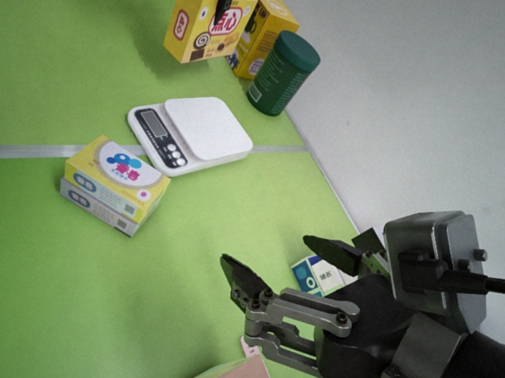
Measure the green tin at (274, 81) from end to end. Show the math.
True size ≈ 13.1 cm
Endpoints: (255, 108), (289, 62)
Apparent size = √((289 - 255)² + (108 - 62)²) = 57 px
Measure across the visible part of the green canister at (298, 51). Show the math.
True size ≈ 10.1 cm
Endpoints: (277, 35), (317, 65)
Apparent size = √((317 - 277)² + (65 - 35)²) = 50 px
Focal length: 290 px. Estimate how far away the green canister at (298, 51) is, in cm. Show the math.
Depth = focal length · true size / apparent size = 290 · 10.1 / 50 = 58.6 cm
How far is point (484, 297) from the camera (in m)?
0.136
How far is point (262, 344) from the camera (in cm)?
15.9
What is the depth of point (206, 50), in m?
0.522
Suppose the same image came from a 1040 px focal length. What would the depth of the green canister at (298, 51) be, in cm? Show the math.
Depth = focal length · true size / apparent size = 1040 · 10.1 / 50 = 210.1 cm
